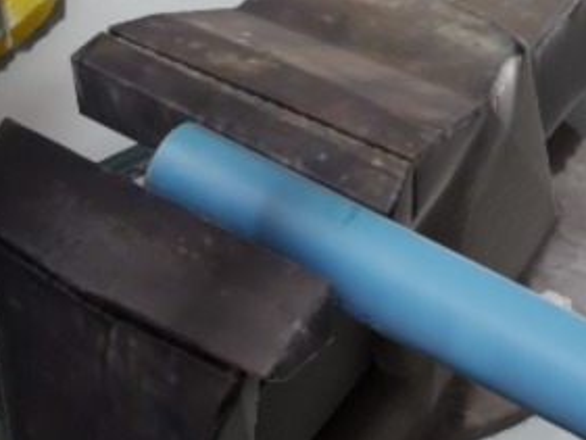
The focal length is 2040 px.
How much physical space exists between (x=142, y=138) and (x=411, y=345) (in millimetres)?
85

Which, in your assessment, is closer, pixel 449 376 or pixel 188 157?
pixel 188 157

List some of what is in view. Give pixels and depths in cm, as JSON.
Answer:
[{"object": "brown bench vise", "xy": [330, 26], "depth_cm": 47.5}]

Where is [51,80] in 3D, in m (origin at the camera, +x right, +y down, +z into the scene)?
(-0.071, -0.041, 0.602)

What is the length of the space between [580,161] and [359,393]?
108 mm

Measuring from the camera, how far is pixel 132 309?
1.325 feet

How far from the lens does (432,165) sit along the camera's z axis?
43.1 centimetres

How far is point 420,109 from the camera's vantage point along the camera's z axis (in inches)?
17.36

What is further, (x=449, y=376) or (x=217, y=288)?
(x=449, y=376)

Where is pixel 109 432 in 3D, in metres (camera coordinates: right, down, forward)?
(-0.038, 0.044, 0.423)

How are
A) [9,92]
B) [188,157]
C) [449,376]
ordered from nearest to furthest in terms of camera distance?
[188,157], [449,376], [9,92]

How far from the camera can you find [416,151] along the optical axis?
422mm

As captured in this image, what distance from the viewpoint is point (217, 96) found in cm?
43.2

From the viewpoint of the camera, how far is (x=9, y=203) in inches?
16.55

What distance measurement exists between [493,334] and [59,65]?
0.252 metres

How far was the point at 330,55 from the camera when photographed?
0.461 m

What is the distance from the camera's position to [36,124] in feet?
1.940

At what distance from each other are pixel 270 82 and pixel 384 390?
0.097 metres
